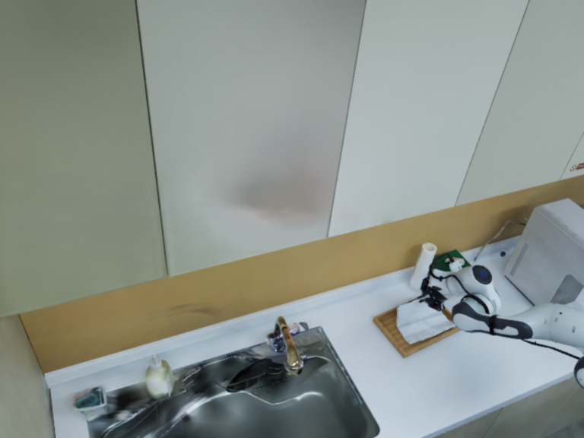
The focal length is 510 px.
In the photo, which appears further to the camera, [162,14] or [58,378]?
[58,378]

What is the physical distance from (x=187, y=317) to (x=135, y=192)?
876 mm

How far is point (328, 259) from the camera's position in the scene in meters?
1.900

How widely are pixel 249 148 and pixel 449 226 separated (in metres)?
1.288

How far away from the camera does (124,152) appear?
0.933 m

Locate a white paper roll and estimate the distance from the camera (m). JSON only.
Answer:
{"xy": [428, 258], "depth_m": 2.013}

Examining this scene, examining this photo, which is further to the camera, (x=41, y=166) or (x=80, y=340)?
(x=80, y=340)

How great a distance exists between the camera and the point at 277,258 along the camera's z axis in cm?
177.8

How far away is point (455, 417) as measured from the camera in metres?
1.706

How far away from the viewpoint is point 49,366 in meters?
1.651

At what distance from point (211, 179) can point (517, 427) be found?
1.790 meters

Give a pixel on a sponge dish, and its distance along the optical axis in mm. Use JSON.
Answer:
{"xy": [91, 411], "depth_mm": 1595}

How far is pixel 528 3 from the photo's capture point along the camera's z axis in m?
1.106

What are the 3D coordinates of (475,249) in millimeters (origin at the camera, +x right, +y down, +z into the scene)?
(814, 136, 2279)

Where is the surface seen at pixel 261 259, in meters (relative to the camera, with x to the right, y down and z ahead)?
(-0.105, 0.138, 1.746)

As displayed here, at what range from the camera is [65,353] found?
1644mm

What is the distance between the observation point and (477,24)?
1.084 m

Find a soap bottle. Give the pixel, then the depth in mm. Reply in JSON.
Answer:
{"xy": [155, 386], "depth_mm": 1635}

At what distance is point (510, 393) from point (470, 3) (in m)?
1.348

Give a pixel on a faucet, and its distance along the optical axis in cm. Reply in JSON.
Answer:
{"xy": [274, 343], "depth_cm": 181.7}

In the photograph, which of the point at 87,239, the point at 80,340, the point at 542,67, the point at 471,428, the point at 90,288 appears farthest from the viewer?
the point at 471,428
